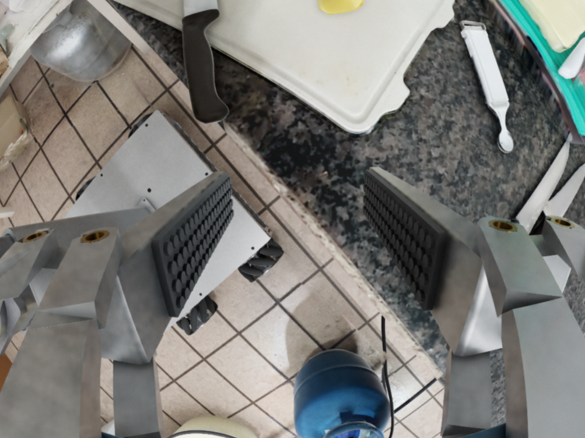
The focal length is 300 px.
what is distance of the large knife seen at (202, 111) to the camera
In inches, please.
Roughly 10.4 in from the viewpoint.
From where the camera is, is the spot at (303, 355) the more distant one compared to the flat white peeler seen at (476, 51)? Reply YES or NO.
YES.
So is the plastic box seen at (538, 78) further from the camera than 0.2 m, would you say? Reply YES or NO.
YES.
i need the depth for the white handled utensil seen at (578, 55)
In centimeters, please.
Approximately 22.2 cm.
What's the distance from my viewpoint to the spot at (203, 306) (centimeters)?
109.1 cm from the camera.
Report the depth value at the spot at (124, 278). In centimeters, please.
Looks like 4.8 cm.
